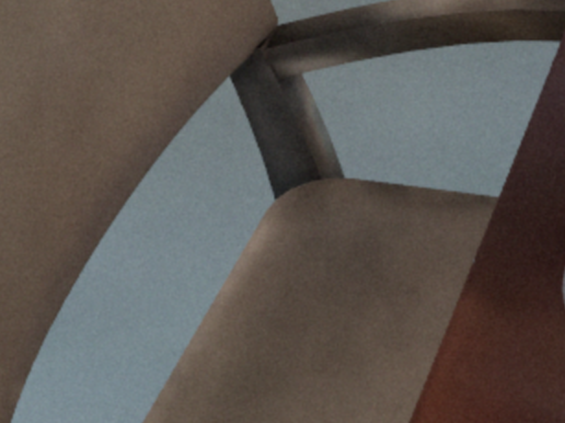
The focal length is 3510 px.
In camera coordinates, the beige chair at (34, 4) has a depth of 2.35 m.
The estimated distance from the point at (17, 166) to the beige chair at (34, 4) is 0.11 m.
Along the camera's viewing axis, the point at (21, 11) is 2.34 m out.
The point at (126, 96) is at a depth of 2.45 m.
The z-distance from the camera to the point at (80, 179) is 2.40 m.
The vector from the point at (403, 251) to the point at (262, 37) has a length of 0.19 m.
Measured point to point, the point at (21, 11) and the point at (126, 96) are 0.14 m apart.
